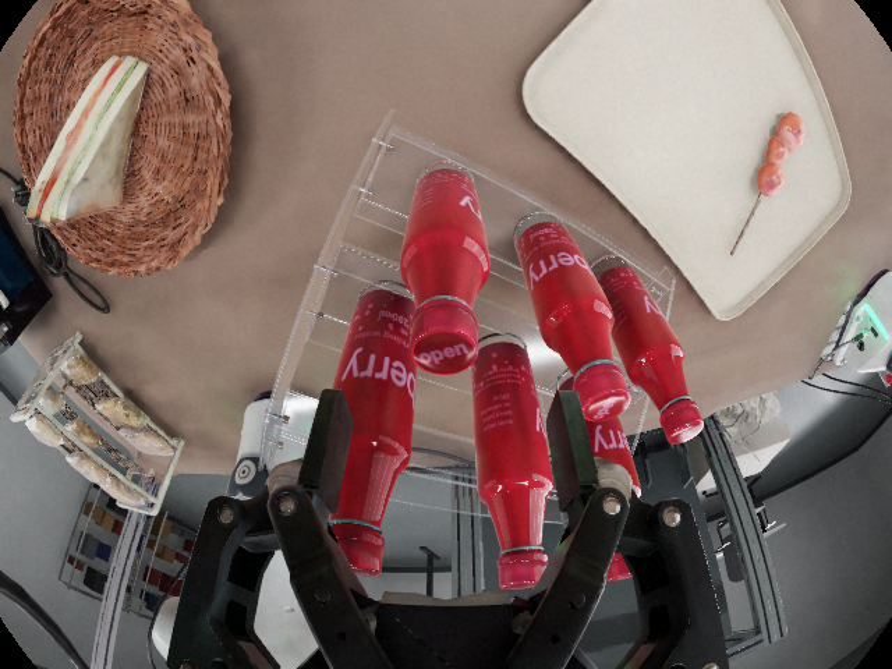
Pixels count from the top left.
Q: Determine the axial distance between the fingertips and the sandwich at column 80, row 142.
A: Around 12.4 cm.
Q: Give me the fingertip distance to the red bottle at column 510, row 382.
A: Around 12.5 cm.
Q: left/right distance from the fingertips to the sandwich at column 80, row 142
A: 28.0 cm to the left.
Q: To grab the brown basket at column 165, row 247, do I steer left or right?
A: Left.
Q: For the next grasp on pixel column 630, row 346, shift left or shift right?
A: Right.
